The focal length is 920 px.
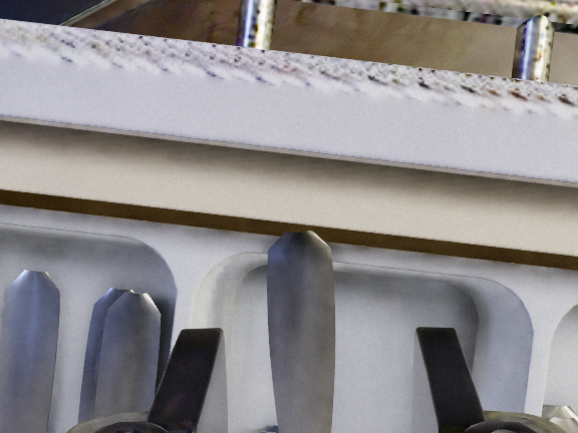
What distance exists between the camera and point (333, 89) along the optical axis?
0.179 m

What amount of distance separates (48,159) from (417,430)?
10.5 cm

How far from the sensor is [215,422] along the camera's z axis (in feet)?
0.479

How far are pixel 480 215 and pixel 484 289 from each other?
0.217 feet

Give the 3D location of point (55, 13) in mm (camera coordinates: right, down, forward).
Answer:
(-238, -208, 952)

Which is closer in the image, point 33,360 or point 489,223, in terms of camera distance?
point 489,223

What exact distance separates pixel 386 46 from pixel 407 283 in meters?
0.772

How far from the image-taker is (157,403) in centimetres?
13.3

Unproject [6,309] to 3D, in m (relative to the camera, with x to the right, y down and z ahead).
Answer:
(-0.087, 0.029, 0.288)

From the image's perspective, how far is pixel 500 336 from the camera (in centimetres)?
26.2

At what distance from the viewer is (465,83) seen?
0.584 feet

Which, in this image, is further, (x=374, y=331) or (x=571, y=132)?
(x=374, y=331)

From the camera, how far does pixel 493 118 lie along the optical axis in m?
0.178

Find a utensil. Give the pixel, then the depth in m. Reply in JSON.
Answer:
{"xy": [22, 390], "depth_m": 0.287}

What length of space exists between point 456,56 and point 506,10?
0.792m

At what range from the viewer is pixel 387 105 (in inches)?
7.04

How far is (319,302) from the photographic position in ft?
0.768

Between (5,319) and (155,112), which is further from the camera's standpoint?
(5,319)
